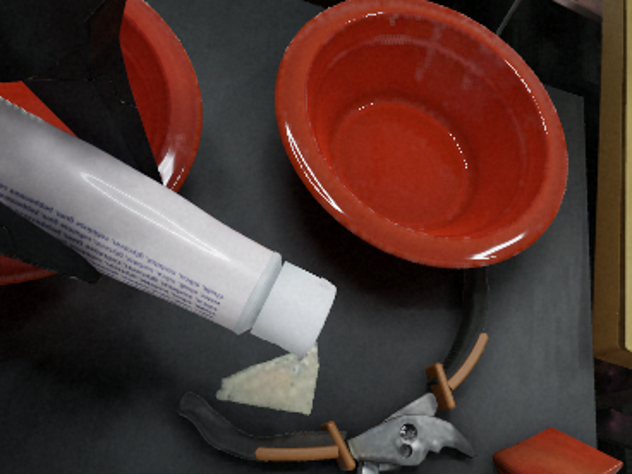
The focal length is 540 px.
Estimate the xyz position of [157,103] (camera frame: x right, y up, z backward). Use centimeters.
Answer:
(-7.7, 6.5, -28.2)

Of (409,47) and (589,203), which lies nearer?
(409,47)

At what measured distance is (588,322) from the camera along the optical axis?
334mm

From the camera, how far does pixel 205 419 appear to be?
24.8 cm

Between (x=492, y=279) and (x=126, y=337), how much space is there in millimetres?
213

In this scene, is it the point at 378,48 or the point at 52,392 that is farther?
the point at 378,48

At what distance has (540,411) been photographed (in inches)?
11.89

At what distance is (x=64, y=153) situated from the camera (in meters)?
0.19

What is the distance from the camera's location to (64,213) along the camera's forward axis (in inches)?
7.23

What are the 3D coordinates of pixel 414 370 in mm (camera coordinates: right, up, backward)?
(56, -75, -296)

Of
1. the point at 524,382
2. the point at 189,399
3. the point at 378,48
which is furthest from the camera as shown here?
the point at 378,48

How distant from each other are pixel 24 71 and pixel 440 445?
0.25 meters

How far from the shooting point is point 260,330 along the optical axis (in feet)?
0.62

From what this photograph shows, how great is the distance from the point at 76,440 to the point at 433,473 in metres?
0.17

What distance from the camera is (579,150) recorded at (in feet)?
1.29

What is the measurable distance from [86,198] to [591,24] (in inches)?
70.63

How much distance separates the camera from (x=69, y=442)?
0.811 feet
